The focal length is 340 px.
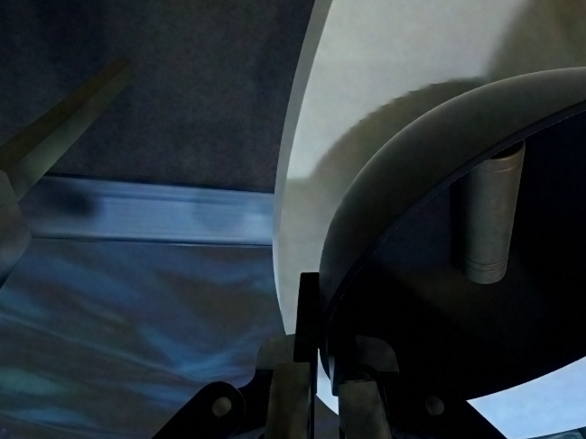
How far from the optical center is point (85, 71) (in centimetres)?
80.7

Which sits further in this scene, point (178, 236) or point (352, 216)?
point (178, 236)

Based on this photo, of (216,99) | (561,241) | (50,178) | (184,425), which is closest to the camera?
(184,425)

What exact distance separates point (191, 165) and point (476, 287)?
90.2 cm

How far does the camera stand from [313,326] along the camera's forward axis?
0.109m

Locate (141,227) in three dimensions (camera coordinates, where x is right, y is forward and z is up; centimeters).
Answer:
(-46.5, 108.0, -2.5)

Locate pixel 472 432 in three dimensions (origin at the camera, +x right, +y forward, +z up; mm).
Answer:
(44, 81, -52)

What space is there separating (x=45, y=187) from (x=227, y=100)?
548mm

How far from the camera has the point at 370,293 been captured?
0.191 m

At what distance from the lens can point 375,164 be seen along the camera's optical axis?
0.112m

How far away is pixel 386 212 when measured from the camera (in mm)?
89

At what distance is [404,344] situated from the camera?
191mm

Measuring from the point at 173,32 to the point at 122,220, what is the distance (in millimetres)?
561

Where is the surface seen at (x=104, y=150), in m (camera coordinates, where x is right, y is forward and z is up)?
(-0.496, 0.930, 0.184)

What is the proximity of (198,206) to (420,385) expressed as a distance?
95.7 centimetres

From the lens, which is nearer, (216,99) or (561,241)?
(561,241)

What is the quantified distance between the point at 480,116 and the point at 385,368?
7.6 centimetres

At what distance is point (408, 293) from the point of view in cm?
20.3

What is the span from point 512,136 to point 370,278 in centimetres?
12.8

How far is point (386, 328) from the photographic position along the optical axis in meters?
0.191

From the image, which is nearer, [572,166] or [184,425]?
[184,425]

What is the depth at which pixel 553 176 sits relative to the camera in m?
0.166

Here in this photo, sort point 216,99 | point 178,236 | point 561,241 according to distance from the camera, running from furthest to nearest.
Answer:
point 178,236
point 216,99
point 561,241
